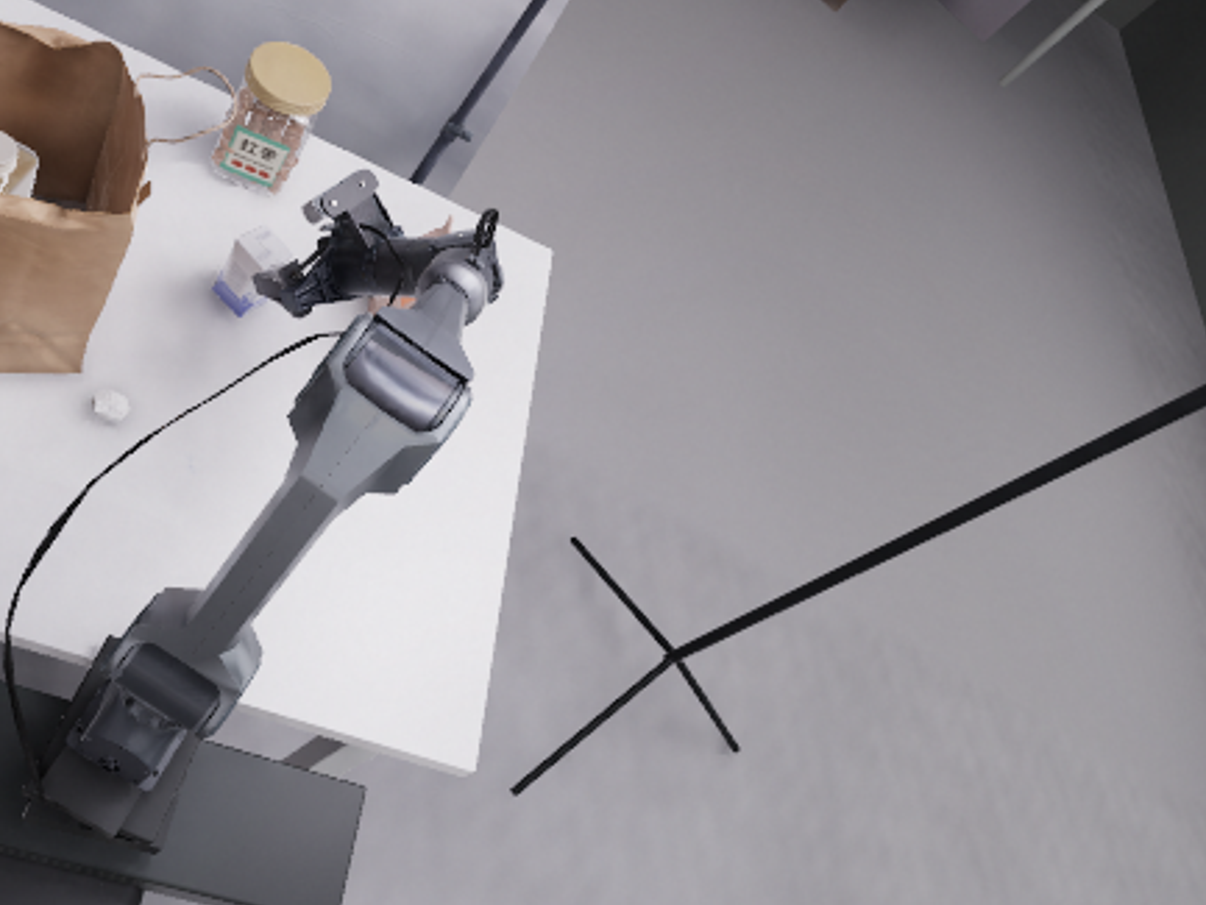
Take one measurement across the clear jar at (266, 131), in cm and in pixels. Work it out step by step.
Physical span ≈ 17.5 cm
Opposite edges: (245, 185), (300, 47)
Apparent span = √((300 - 245)² + (185 - 47)²) = 149 px
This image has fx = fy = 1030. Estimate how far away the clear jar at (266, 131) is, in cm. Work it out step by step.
Distance = focal length × physical span / apparent span = 1030 × 17.5 / 149 = 121.0 cm
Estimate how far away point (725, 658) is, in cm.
217.0
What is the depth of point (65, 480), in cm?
95.3
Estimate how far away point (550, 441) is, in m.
2.248
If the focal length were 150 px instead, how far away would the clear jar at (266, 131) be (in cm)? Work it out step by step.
Distance = focal length × physical span / apparent span = 150 × 17.5 / 149 = 17.6 cm
